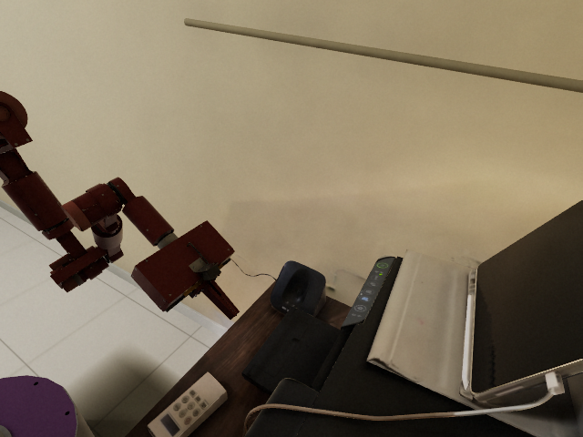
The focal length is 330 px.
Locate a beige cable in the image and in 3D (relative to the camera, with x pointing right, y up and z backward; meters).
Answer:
(555,389), at (0.233, -0.151, -0.289)

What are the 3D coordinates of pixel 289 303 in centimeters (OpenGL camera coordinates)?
(-0.5, -18.0, -69.2)

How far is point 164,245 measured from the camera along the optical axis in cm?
57.6

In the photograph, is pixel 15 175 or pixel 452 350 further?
pixel 15 175

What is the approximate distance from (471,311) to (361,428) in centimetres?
23.6

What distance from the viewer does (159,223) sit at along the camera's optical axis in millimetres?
581

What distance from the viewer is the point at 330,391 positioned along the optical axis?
38.1cm

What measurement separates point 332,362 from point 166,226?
0.36m

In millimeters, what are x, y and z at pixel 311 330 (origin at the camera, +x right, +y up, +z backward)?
(38, -211, -614)

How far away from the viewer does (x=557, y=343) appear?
0.32 metres

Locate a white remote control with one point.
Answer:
(189, 410)

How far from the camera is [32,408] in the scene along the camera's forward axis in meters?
0.99

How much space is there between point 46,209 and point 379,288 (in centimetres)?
74.8

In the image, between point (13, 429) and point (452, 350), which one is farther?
point (13, 429)

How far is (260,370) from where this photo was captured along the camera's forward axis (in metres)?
0.54

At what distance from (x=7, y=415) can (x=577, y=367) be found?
4.502 feet

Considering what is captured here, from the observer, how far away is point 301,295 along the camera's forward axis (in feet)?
2.31

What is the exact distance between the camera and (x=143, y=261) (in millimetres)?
531

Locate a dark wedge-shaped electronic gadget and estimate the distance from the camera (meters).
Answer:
(304,285), 0.704 meters

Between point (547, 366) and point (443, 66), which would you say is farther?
point (443, 66)
